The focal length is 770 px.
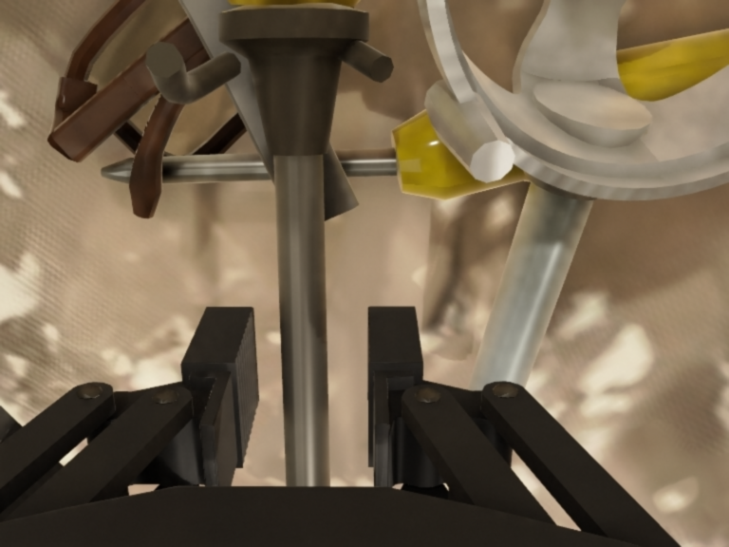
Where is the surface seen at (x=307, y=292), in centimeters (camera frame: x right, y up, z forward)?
(-0.9, -0.3, 11.8)

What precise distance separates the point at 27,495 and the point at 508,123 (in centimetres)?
48.8

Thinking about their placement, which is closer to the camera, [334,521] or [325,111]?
[334,521]

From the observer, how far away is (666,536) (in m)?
0.077

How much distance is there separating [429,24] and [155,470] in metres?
0.070

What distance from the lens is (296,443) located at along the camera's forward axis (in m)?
0.124

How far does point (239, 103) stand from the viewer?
129mm

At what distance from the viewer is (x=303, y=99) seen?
4.28 inches

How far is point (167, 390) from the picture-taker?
10.2 cm

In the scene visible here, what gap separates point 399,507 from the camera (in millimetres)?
77

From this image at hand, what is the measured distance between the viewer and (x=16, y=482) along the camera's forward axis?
0.087 metres

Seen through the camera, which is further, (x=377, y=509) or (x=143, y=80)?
(x=143, y=80)

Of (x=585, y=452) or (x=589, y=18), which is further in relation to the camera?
(x=589, y=18)

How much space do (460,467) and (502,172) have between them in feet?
0.121

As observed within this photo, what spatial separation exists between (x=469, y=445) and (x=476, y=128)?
0.128 feet

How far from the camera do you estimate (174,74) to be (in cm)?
8.0

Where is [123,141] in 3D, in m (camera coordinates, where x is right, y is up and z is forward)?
(-0.048, 0.026, 0.153)
